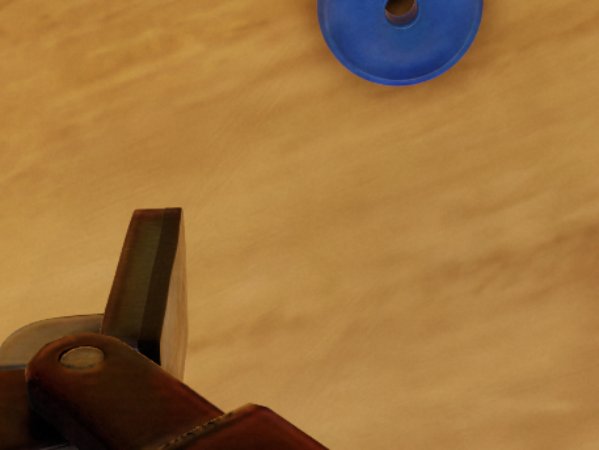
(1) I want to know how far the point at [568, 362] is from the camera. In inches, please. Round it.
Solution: About 12 inches from the camera.
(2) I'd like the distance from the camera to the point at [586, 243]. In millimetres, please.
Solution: The depth is 289 millimetres.
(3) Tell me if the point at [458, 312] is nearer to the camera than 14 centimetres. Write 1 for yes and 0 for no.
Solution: 0
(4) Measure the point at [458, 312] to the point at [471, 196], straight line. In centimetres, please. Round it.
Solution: It's about 3 centimetres.
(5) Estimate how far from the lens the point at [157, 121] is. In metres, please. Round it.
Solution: 0.27 metres or so.
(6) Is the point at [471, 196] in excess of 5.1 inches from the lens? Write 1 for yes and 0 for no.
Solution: 1
